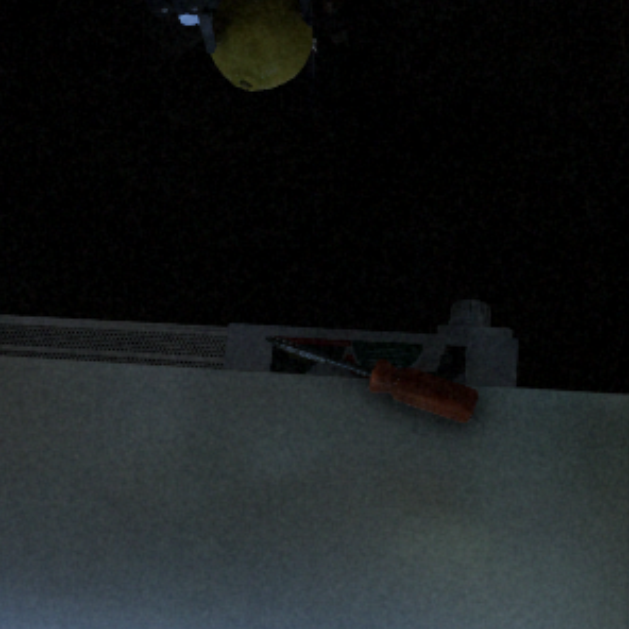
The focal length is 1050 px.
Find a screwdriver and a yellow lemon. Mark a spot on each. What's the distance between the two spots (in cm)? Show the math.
Screwdriver: at (409, 389), depth ≈ 87.3 cm
Yellow lemon: at (270, 56), depth ≈ 67.0 cm
Gap across the image ≈ 25.1 cm
Depth gap = 87.3 − 67.0 = 20.3 cm
Distance = √(gap across the image² + depth gap²) = √(25.1² + 20.3²) = 32.3 cm
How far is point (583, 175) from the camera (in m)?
1.77
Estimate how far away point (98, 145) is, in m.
1.99
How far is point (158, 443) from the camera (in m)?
0.93
